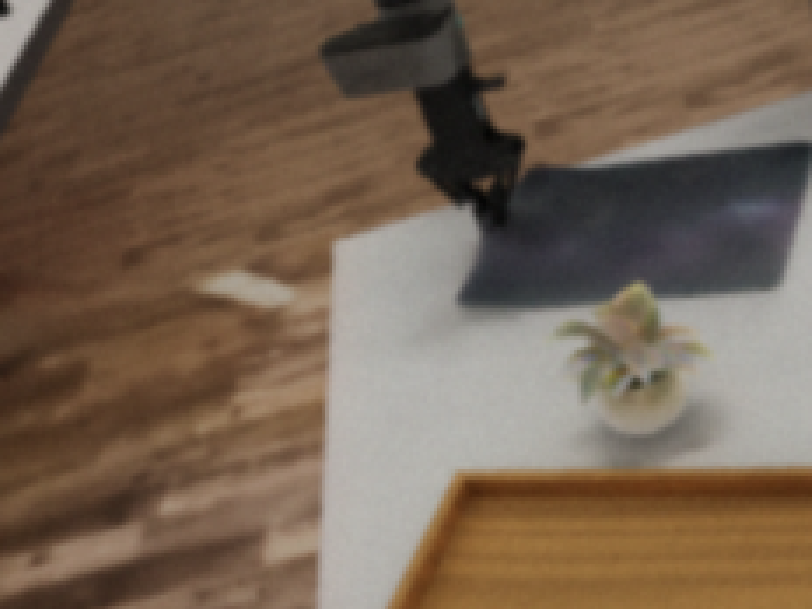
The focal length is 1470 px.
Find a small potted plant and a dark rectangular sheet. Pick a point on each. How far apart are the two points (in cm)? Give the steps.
Small potted plant: at (621, 355), depth ≈ 92.8 cm
Dark rectangular sheet: at (568, 218), depth ≈ 122.2 cm
Difference across the image ≈ 11.3 cm
Depth difference = 122.2 - 92.8 = 29.4 cm
Distance = √(difference across the image² + depth difference²) = √(11.3² + 29.4²) = 31.5 cm
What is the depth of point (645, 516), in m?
0.888
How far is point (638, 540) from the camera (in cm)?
87.2
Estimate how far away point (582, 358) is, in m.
0.946
